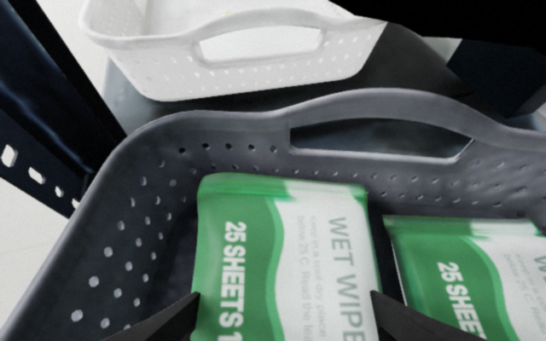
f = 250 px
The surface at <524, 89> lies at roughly 209 millimetres from the camera.
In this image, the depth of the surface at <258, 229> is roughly 115 millimetres.
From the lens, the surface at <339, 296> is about 100 millimetres away.
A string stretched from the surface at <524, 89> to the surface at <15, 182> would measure 364 millimetres.
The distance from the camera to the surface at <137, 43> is 172 millimetres.
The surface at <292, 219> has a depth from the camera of 120 millimetres.
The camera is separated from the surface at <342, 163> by 147 millimetres.
